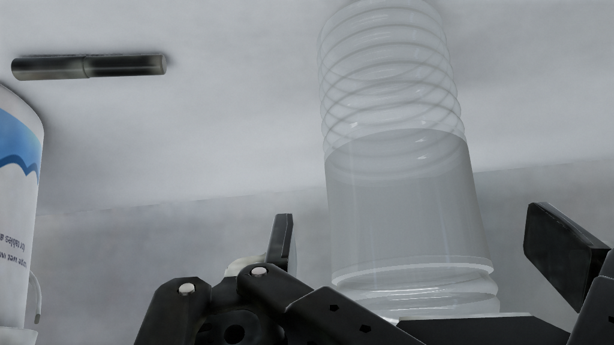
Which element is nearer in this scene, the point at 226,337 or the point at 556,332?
the point at 556,332

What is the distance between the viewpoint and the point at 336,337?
0.276 feet

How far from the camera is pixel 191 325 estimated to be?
98mm

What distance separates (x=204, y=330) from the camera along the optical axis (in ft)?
0.36

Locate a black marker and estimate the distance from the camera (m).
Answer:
(46, 70), 0.232 m

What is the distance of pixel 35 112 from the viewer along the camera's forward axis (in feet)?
0.94

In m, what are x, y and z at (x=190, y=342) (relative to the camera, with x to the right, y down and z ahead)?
(-0.025, 0.037, 0.093)

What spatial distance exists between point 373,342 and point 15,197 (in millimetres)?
253

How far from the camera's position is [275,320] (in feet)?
0.33

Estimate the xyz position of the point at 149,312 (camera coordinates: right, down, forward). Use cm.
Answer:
(-3.7, 3.3, 10.0)

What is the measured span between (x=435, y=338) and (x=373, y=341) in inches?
0.73

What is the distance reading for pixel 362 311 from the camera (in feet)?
0.30

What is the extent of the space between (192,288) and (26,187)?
0.21 m

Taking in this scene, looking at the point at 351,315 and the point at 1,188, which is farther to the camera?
the point at 1,188

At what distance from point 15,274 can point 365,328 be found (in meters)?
0.24

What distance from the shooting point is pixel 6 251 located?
24.0 cm

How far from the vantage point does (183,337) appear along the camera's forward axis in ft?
0.30

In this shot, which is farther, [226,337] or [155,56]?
[155,56]
